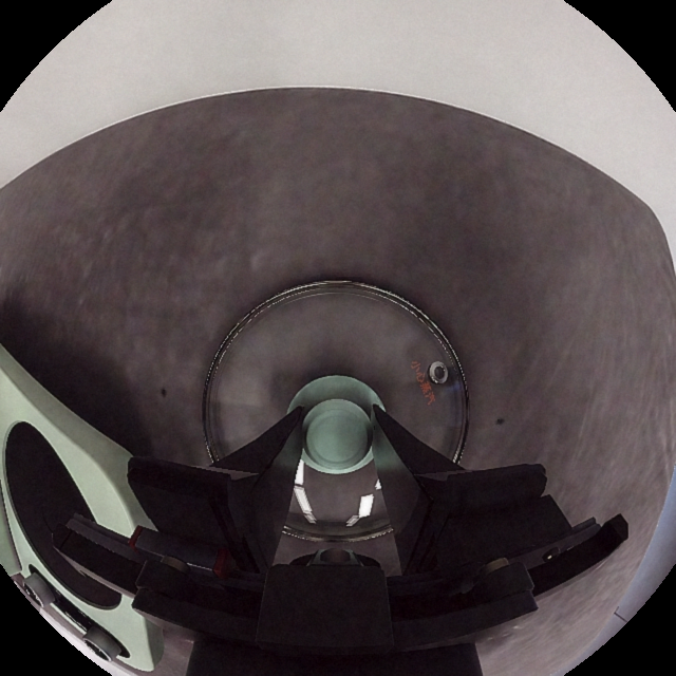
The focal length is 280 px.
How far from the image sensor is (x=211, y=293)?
0.166 m

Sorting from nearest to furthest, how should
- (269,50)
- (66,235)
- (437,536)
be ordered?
(437,536) → (269,50) → (66,235)

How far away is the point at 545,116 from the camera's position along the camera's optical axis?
166 mm

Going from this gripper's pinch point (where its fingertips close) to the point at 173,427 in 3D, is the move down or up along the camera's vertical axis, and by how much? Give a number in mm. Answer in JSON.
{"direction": "down", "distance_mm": 21}

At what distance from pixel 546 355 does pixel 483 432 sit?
7.5cm

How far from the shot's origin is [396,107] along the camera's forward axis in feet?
0.621

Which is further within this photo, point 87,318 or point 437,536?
point 87,318

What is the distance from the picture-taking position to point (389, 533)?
5.86 inches

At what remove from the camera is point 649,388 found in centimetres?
16.1

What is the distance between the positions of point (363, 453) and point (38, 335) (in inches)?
12.33

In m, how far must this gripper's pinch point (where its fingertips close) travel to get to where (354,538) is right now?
0.084

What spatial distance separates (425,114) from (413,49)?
6.7cm

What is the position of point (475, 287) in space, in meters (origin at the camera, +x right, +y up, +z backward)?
(0.092, 0.033, -0.169)

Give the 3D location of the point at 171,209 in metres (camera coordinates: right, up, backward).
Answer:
(-0.129, 0.099, -0.174)

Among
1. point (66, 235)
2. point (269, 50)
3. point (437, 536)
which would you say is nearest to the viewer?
point (437, 536)

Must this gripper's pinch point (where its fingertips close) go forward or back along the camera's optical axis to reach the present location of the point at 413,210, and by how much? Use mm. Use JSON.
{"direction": "forward", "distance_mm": 47}

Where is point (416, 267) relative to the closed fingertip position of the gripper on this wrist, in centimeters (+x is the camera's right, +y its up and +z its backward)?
(5.0, 8.2, -4.2)

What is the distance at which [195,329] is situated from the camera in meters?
0.163

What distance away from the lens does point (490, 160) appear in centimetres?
18.4

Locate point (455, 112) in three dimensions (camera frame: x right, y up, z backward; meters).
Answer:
(0.113, 0.217, -0.191)

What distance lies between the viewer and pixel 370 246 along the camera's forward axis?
0.561ft

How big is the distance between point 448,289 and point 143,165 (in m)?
0.285

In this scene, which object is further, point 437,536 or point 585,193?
point 585,193

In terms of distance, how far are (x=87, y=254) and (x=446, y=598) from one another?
311 millimetres

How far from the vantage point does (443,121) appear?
18.8cm

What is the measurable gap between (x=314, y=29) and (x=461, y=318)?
0.264 meters
